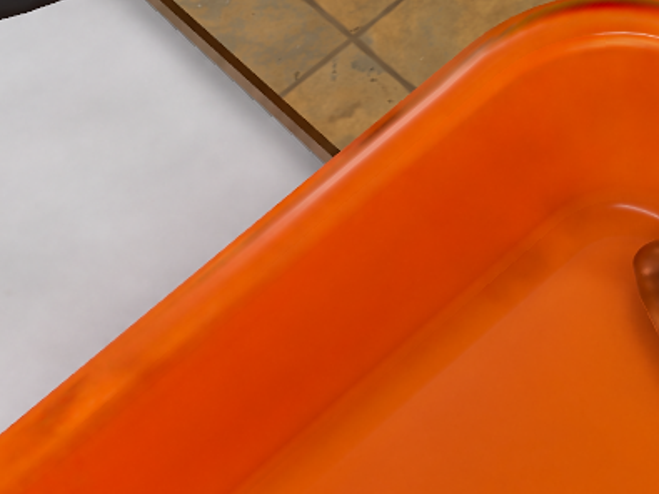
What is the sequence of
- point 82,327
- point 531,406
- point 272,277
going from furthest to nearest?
point 82,327
point 531,406
point 272,277

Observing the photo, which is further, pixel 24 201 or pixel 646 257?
pixel 24 201

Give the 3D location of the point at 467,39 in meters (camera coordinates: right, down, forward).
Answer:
(0.102, -0.153, 1.312)

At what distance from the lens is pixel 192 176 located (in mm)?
382

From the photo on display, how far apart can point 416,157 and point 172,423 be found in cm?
6.4

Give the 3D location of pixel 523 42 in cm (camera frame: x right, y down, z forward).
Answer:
(3.5, -3.7, 32.4)

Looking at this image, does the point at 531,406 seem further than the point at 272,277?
Yes

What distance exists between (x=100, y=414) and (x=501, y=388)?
0.08m

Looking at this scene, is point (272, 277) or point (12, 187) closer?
point (272, 277)

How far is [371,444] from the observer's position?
0.34 meters

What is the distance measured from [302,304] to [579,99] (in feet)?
0.21

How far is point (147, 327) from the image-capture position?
0.31 m

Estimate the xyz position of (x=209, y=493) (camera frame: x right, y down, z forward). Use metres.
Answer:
(-0.022, 0.045, 0.331)

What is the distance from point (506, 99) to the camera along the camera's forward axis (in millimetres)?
327

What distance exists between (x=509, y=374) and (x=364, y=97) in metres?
0.98

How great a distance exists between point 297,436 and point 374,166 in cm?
5.6

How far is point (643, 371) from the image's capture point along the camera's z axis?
33.3 cm

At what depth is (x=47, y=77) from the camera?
0.41m

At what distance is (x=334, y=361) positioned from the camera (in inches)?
13.13

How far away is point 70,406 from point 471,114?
88 mm

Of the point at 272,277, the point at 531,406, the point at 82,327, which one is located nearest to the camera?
the point at 272,277

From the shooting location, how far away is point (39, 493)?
1.006 feet

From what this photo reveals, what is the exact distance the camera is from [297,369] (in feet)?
1.08
